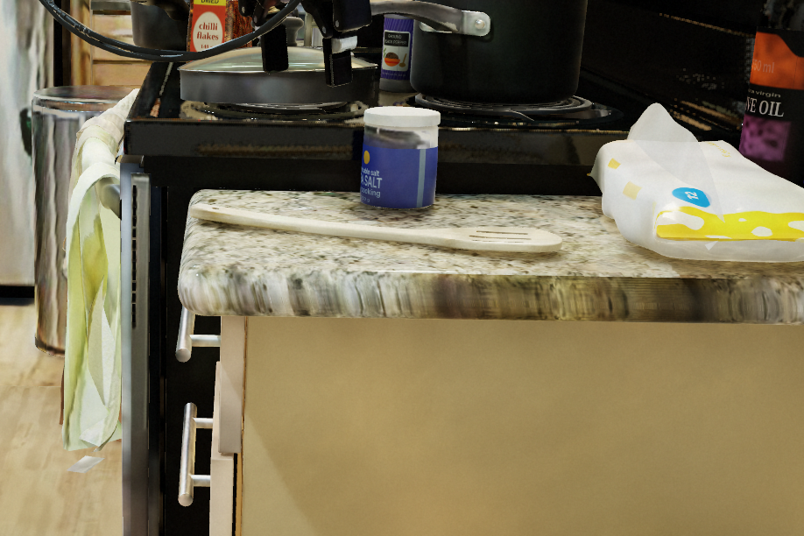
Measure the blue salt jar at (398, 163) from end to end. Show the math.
Actual span ≈ 7.1 cm
Endpoints: (397, 209), (400, 127)
Apparent span = √((400 − 397)² + (209 − 127)²) = 82 px
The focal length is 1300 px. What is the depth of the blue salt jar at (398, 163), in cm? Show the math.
Distance = focal length × actual span / apparent span = 1300 × 7.1 / 82 = 112.6 cm
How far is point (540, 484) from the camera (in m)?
1.041
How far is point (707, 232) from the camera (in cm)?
92.2
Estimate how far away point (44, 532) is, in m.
2.392
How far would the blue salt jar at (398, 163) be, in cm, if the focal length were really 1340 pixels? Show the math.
Distance = focal length × actual span / apparent span = 1340 × 7.1 / 82 = 116.0 cm
